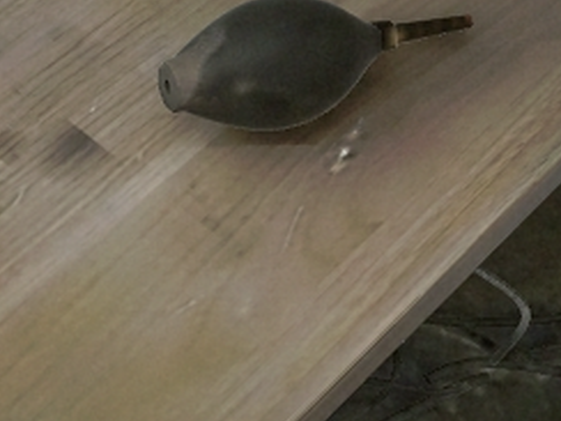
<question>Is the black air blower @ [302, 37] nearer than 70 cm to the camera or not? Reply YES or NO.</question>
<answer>YES</answer>
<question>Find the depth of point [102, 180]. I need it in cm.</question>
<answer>54.9 cm</answer>
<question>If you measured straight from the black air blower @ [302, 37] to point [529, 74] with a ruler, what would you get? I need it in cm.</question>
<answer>10.9 cm</answer>
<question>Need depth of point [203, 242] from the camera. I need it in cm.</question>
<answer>53.1 cm</answer>
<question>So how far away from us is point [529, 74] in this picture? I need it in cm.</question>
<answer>57.4 cm</answer>
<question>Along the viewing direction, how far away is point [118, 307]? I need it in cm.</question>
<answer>51.6 cm</answer>
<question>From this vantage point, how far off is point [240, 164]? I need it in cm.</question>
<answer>55.2 cm</answer>
